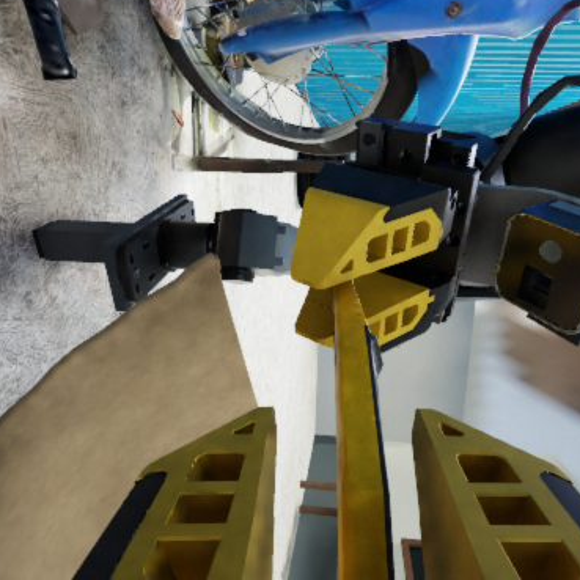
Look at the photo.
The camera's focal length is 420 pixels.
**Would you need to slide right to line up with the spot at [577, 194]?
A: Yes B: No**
A

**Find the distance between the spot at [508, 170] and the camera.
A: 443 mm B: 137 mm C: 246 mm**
C

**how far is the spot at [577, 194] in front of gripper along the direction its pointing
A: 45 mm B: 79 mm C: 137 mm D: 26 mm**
C

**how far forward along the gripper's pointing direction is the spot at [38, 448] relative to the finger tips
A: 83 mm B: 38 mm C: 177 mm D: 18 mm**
B

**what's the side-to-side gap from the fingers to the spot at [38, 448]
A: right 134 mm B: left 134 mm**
B

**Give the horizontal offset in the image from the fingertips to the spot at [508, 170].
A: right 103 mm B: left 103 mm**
A

